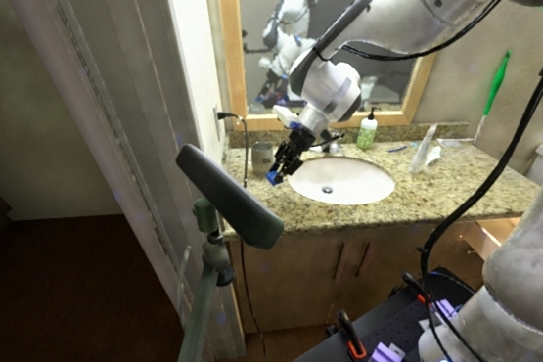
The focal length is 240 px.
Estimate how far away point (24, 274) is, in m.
1.556
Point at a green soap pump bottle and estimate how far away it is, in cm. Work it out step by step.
Pixel: (370, 125)
Opposite edges: (362, 149), (369, 121)
Span in the image = √((369 − 362)² + (149 − 121)²) = 29 px
Physical span ≈ 12.6 cm
Depth = focal length × physical span / span in the image = 240 × 12.6 / 29 = 104.3 cm
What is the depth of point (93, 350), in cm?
121.9
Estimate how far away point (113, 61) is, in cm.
37.6
